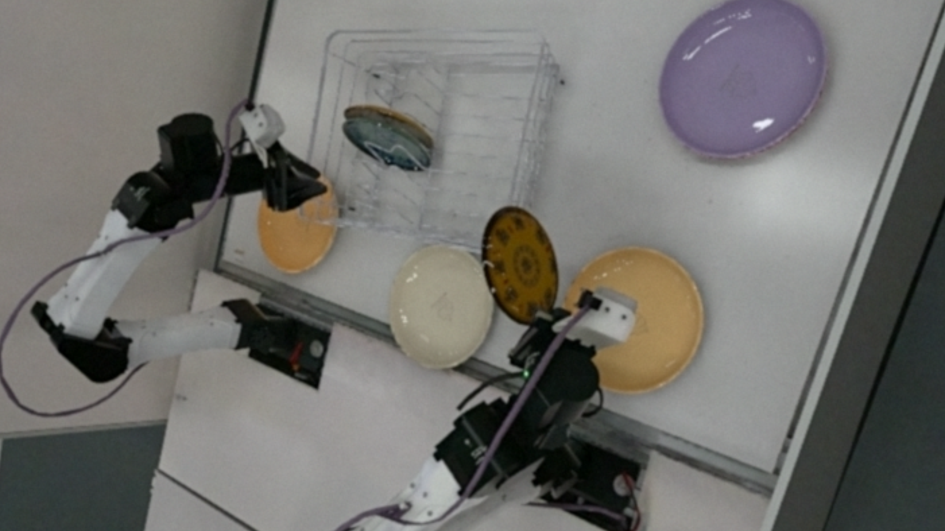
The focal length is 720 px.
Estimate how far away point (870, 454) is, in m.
1.515
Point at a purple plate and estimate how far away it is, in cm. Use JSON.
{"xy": [781, 53], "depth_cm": 88.5}
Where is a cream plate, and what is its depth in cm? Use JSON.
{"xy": [453, 320], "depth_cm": 115.9}
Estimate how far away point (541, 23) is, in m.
1.082
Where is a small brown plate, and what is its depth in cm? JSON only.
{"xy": [516, 270], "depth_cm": 91.9}
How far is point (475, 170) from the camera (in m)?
1.146
